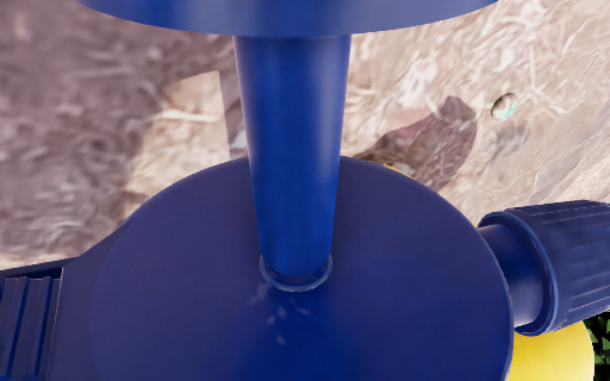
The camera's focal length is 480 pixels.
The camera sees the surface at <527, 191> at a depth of 20.8 in.
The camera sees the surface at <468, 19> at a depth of 11.0 in.
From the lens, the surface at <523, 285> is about 2.7 in away.
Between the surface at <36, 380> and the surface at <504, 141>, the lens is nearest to the surface at <36, 380>.
